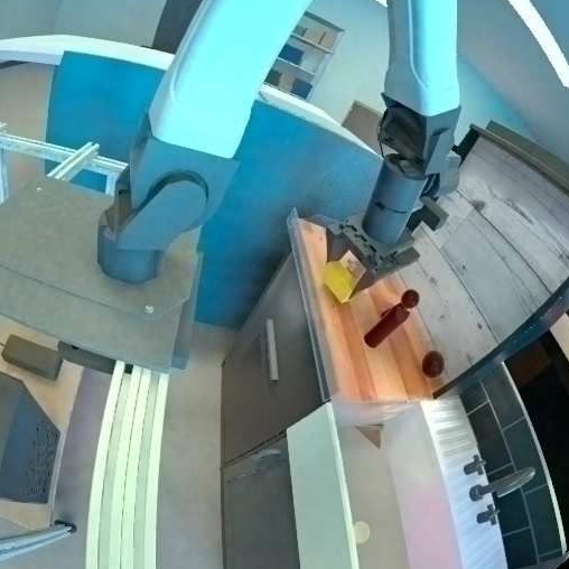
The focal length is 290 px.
Which is closer to the camera if you compare point (x=266, y=273) and the yellow block at pixel (x=343, y=283)?

The yellow block at pixel (x=343, y=283)

Give me the range from the camera to the dark red cylinder at pixel (x=380, y=335). (in mm)

393mm

Compared to point (x=94, y=492), how much farther from the lens is point (x=183, y=421) (mm)?

590mm

Camera-wise, point (x=197, y=460) or the dark brown egg at pixel (x=430, y=369), which is closer?

The dark brown egg at pixel (x=430, y=369)

Does point (x=231, y=215) appear closer to the camera than point (x=346, y=286) in this picture? Return a boolean.

False

From this vantage point, how far off is point (x=196, y=445) (mm)?

672mm

Length of the straight line joining the dark red cylinder at pixel (x=380, y=335) and the yellow block at pixel (x=343, y=283) (mm)?

93mm

Measure how far the dark brown egg at pixel (x=430, y=369) and point (x=346, y=286) are from each other. (in mm)

187mm

